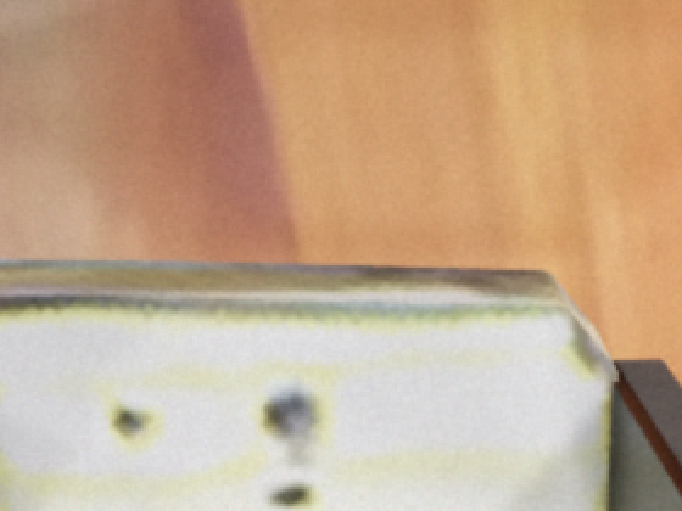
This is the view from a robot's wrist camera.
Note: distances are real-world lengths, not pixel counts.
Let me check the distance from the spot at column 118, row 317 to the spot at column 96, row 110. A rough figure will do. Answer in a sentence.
Measured point to point, the spot at column 118, row 317 and the spot at column 96, row 110 are 8 centimetres apart.
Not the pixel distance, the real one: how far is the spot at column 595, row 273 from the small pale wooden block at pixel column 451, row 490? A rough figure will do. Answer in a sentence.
Measured point to point, the spot at column 595, row 273 and the small pale wooden block at pixel column 451, row 490 are 8 centimetres apart.
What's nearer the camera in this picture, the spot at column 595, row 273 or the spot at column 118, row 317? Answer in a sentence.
Of the spot at column 595, row 273 and the spot at column 118, row 317, the lower depth value goes to the spot at column 118, row 317.
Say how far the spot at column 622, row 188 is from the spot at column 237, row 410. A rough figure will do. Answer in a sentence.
From the spot at column 622, row 188 to the spot at column 237, row 410 it is 9 centimetres.
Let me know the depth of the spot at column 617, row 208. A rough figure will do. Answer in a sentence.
Judging by eye, the spot at column 617, row 208 is 21 centimetres from the camera.
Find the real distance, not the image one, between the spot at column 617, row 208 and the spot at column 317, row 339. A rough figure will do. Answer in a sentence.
A straight line from the spot at column 617, row 208 to the spot at column 317, row 339 would be 9 centimetres long.
